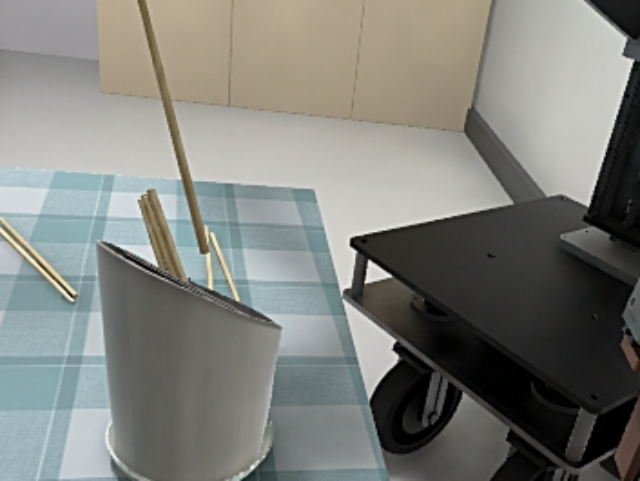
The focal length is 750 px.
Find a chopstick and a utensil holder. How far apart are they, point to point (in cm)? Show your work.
Chopstick: at (194, 207), depth: about 47.0 cm
Utensil holder: at (156, 356), depth: about 45.6 cm
Gap across the image: about 9.5 cm
Depth gap = 47.0 - 45.6 = 1.4 cm
Total distance = sqrt(gap across the image^2 + depth gap^2) = sqrt(9.5^2 + 1.4^2) = 9.6 cm
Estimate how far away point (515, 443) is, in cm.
103.7
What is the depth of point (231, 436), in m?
0.509
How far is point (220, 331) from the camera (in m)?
0.450
